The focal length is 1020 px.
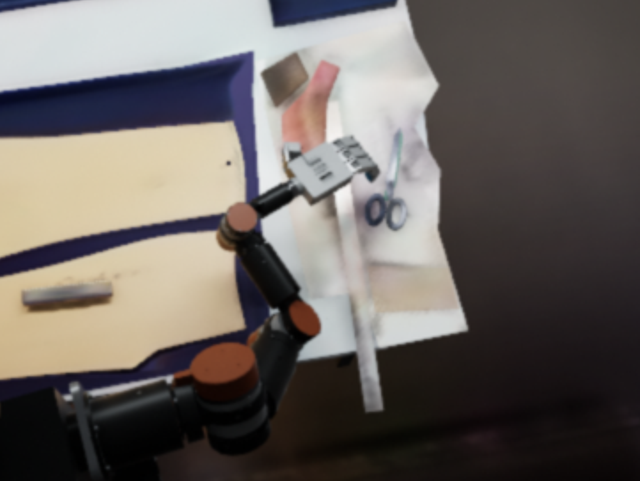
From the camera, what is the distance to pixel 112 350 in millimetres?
2261

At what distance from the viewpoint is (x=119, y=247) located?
234.3cm

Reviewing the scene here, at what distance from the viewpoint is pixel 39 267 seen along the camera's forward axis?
2318 millimetres

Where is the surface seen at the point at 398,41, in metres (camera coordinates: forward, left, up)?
(2.585, -0.198, 0.505)

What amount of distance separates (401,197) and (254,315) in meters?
0.456

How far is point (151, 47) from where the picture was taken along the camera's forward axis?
8.281ft

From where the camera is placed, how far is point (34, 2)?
252.0cm

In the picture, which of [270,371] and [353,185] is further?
[353,185]

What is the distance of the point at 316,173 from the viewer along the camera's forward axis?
2.212 m

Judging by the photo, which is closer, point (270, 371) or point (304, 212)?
point (270, 371)

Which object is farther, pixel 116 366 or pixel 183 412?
pixel 116 366

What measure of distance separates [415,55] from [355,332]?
0.737 m

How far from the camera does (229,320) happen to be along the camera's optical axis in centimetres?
231.4

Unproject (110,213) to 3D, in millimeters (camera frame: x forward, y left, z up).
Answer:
(2370, 490, 62)

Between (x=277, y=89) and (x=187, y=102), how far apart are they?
225 mm

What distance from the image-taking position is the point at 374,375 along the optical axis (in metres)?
2.305

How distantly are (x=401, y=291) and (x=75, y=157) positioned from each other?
2.740 ft
